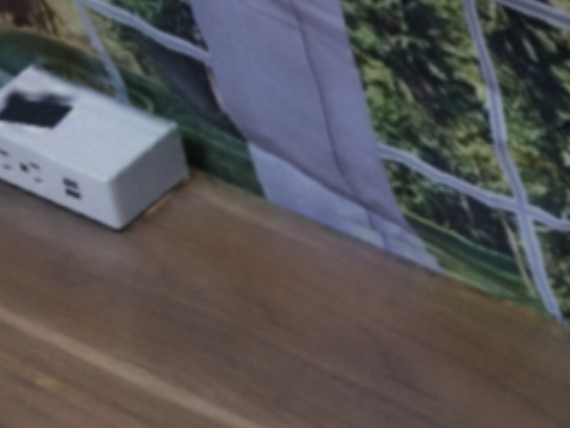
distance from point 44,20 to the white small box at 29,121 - 0.08 metres
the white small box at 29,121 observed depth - 4.44 metres
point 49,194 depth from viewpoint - 4.44 metres
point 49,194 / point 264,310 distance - 0.21 metres
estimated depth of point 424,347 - 4.25 metres
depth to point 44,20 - 4.48 metres
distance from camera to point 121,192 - 4.39 metres
